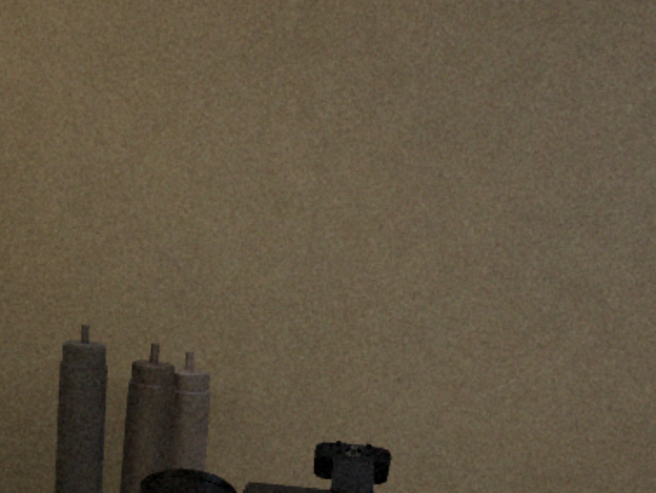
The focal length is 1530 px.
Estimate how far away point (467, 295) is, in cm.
322.3
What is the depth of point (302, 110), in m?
3.212
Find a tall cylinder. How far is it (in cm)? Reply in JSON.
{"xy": [72, 438], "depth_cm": 290.8}
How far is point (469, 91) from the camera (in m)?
3.169
